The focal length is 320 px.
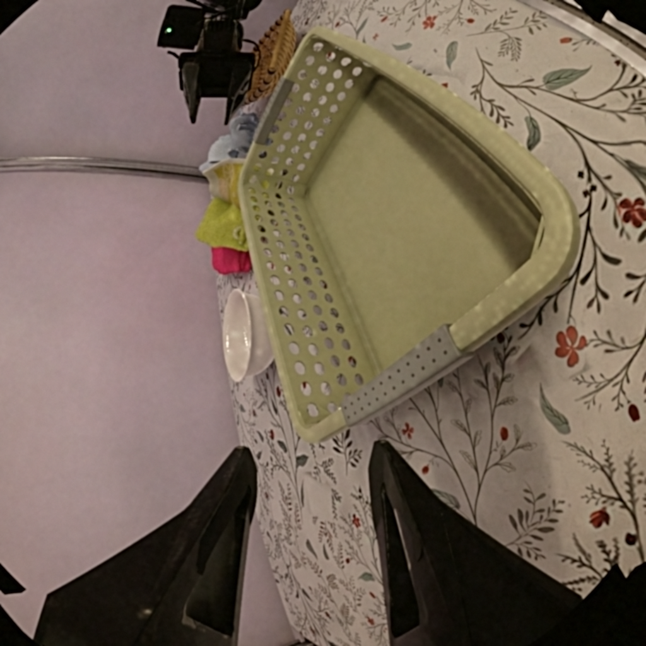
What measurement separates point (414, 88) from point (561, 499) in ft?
0.730

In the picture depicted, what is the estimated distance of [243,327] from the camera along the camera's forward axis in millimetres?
445

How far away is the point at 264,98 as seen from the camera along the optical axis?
1.679ft

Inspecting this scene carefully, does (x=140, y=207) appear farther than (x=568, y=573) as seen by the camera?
Yes

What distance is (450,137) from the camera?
0.184m

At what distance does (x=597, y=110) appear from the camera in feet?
0.322

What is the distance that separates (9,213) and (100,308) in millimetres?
412

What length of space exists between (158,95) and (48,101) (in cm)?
30.5

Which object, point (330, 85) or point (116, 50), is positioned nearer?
point (330, 85)

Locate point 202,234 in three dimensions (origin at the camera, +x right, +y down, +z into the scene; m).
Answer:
(-0.188, -0.137, 0.458)

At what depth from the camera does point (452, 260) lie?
0.629 ft

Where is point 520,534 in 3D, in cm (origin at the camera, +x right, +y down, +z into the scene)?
(12.1, 13.0, 13.8)

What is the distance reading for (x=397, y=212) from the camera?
23.2cm

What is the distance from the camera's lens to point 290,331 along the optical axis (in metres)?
0.389

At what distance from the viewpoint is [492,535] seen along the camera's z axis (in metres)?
0.154

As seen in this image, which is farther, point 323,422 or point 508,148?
point 323,422

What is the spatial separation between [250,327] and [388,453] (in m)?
0.279
